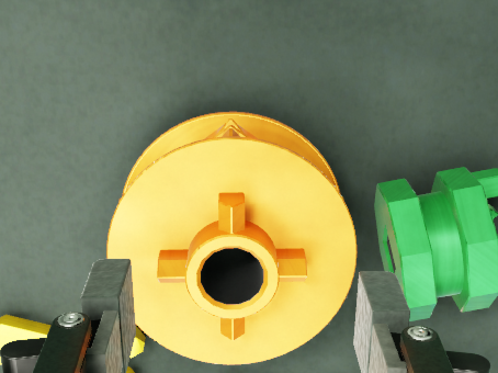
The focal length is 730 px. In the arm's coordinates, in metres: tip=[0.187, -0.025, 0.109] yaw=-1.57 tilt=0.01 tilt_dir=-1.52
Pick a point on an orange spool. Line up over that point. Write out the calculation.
Orange spool: pixel (203, 284)
Spot straight below the gripper: (241, 209)
Error right in the picture ≈ -0.010 m
Error up in the picture ≈ -0.002 m
Picture right, in the arm's axes = (cos(yaw), sin(yaw)) = (cos(-1.57), sin(-1.57)) = (0.001, -1.000)
Picture up, in the arm's axes = (-sin(yaw), cos(yaw)) = (1.000, 0.001)
Move = error right × picture right + error up × picture up = -0.010 × (0.001, -1.000) + (-0.002) × (1.000, 0.001) = (-0.002, 0.010) m
Goal = tip + move = (0.187, -0.025) + (-0.002, 0.010) = (0.185, -0.015) m
Length of the move = √((-0.002)² + 0.010²) = 0.010 m
Already lined up (within 0.02 m)? 0.010 < 0.02, so yes
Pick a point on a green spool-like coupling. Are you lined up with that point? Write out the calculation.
Green spool-like coupling: pixel (423, 248)
Spot straight below the gripper: (241, 209)
Error right in the picture ≈ 0.044 m
Error up in the picture ≈ 0.003 m
Picture right, in the arm's axes = (cos(yaw), sin(yaw)) = (cos(-1.57), sin(-1.57)) = (0.001, -1.000)
Picture up, in the arm's axes = (-sin(yaw), cos(yaw)) = (1.000, 0.001)
Move = error right × picture right + error up × picture up = 0.044 × (0.001, -1.000) + 0.003 × (1.000, 0.001) = (0.003, -0.044) m
Goal = tip + move = (0.187, -0.025) + (0.003, -0.044) = (0.190, -0.069) m
Length of the move = √(0.003² + (-0.044)²) = 0.044 m
Lined up (within 0.02 m)? 0.044 ≥ 0.02, so no
